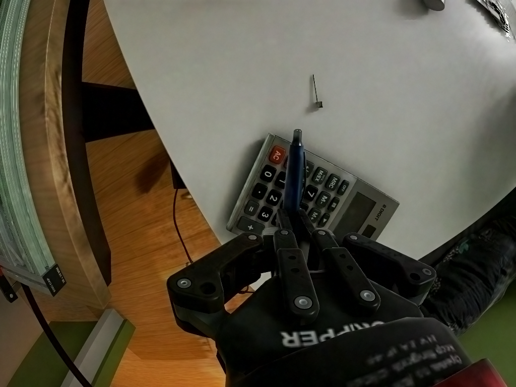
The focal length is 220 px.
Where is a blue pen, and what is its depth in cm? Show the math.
Location: (295, 197)
Endpoints: (285, 179), (306, 181)
Span in the image = sqrt((306 - 285)**2 + (181 - 179)**2) = 21 px
Physical span ~ 1.5 cm
Distance from the camera = focal length * physical span / span in the image = 220 * 1.5 / 21 = 15.7 cm
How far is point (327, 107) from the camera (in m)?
0.186
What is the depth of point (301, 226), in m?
0.147
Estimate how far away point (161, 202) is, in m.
1.012
